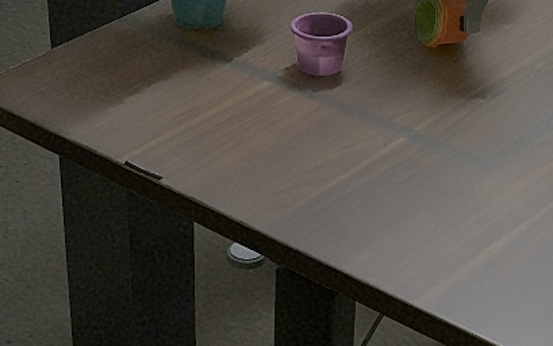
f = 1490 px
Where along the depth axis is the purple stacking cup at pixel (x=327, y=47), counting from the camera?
153 cm

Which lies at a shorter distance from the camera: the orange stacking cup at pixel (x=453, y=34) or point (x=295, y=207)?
point (x=295, y=207)

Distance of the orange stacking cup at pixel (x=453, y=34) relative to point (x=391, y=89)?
11 cm

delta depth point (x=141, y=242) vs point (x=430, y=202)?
86 cm

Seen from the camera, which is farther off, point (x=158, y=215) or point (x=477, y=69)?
point (x=158, y=215)

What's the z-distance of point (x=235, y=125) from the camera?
146 cm

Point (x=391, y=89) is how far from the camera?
153 cm

